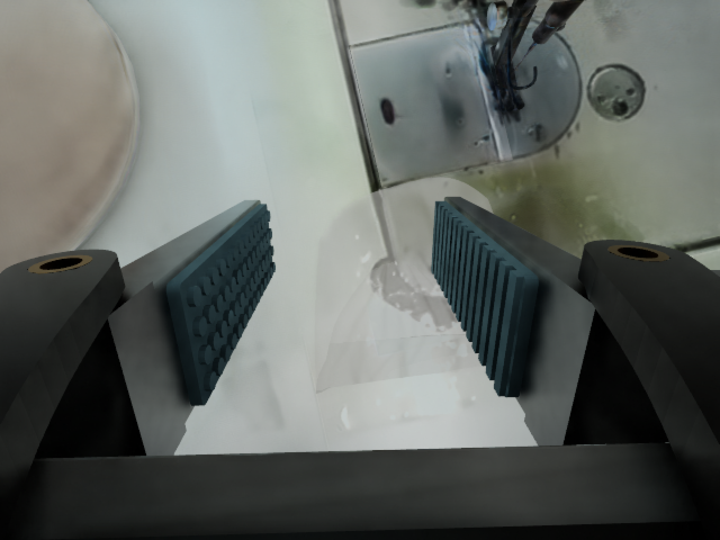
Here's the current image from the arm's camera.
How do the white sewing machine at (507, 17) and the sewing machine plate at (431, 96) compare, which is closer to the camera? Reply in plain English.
It looks like the white sewing machine is nearer.

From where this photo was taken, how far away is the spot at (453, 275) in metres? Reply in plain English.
The camera is 0.092 metres from the spot at (453, 275).

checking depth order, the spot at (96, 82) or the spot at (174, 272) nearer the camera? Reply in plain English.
The spot at (174, 272) sits closer.

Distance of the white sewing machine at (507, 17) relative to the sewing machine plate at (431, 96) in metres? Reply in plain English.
Roughly 0.040 metres in a straight line.

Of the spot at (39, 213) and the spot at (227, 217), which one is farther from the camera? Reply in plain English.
The spot at (39, 213).

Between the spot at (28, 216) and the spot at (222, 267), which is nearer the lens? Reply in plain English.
That would be the spot at (222, 267).

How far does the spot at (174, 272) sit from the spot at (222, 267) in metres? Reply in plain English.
~0.012 metres

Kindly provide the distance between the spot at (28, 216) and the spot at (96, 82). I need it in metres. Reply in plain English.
~0.059 metres

